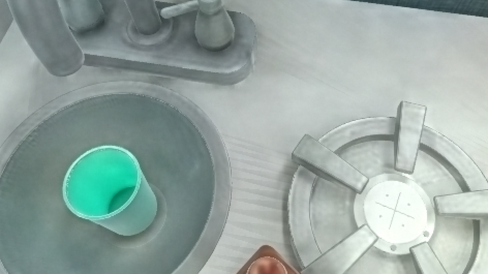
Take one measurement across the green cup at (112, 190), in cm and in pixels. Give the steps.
Real size ≈ 4.8 cm
Edge pixels: (97, 224), (129, 152)
Size in the image = sqrt((129 - 97)^2 + (224 - 152)^2) = 79 px
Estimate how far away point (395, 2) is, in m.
0.351
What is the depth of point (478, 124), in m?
0.303
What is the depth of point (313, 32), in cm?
34.0
